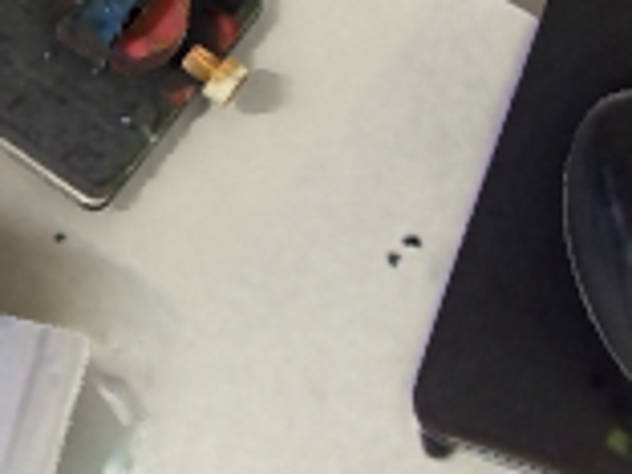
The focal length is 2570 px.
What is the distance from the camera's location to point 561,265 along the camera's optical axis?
0.84 metres

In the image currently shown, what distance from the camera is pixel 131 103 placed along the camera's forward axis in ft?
2.70

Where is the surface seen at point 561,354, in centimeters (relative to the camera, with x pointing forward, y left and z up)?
(82.9, -7.9, -3.8)

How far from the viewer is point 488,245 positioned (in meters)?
0.83

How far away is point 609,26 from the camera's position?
86.0 centimetres

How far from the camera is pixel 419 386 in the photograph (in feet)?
2.69

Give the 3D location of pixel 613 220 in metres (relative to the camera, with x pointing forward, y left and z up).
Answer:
(0.815, -0.095, 0.005)

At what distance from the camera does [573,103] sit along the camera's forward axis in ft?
2.79

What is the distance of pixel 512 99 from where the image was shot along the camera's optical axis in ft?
2.79

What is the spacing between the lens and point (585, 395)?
0.83m

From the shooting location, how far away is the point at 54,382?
30.54 inches
